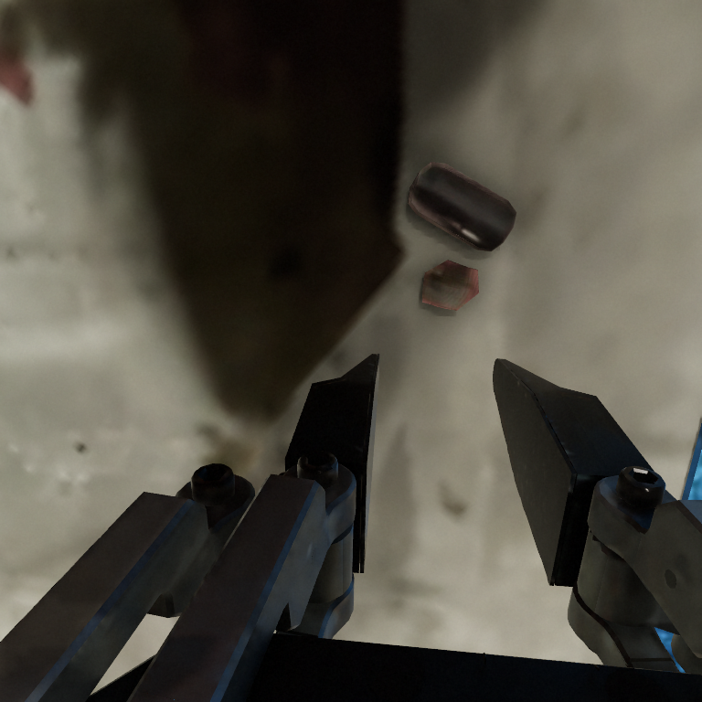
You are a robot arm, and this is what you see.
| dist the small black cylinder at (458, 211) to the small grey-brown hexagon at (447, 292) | 1.3 in |
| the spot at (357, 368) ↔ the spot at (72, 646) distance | 3.2 in |
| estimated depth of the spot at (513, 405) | 4.3 in |
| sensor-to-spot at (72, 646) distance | 1.5 in |
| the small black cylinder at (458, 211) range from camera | 7.7 in |
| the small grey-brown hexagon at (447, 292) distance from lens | 8.3 in |
